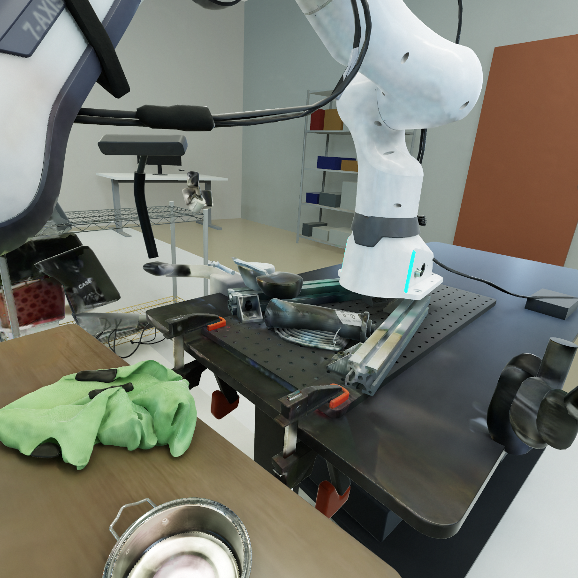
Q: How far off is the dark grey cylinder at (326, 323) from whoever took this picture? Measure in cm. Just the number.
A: 59.1
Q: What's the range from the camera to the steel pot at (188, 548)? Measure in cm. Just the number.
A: 29.4
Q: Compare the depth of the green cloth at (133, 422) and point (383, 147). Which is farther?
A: point (383, 147)
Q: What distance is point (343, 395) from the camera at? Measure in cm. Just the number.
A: 45.1
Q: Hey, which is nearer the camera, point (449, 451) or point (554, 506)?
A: point (449, 451)
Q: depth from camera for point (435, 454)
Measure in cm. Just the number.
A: 39.8
